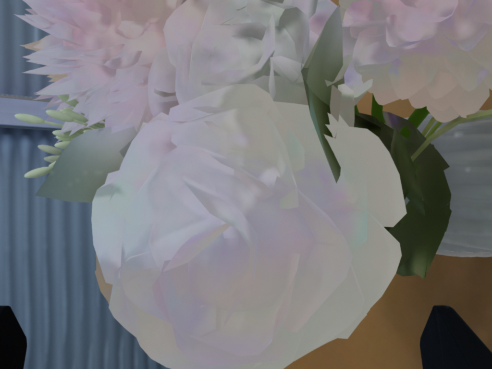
how far do I still have to push forward to be even with the spot at pixel <276, 173>
Roughly 21 millimetres.
how far do I still have to push forward to be even with the spot at pixel <215, 275>
Roughly 5 millimetres.
how far do I still have to push forward to be even with the spot at pixel <394, 27>
Roughly 38 millimetres.
Within 10 millimetres, is the end effector aimed at the spot at pixel <276, 173>? (Y/N)
N.
Should the end effector go left or right so it's aligned with the spot at pixel <394, 27>?
Right.
